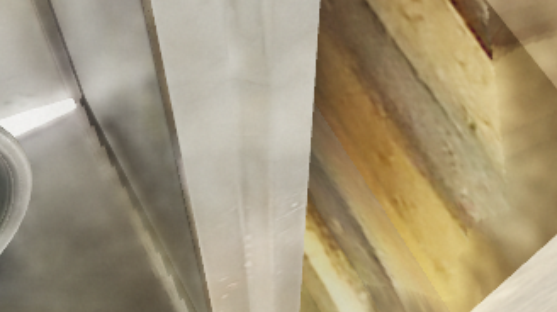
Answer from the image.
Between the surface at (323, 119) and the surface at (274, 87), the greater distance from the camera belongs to the surface at (323, 119).
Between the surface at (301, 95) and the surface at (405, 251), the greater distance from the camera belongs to the surface at (405, 251).
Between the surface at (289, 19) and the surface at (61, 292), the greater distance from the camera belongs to the surface at (61, 292).
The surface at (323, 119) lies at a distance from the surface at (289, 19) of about 96.6 cm.
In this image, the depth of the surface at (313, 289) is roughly 167.6 cm.
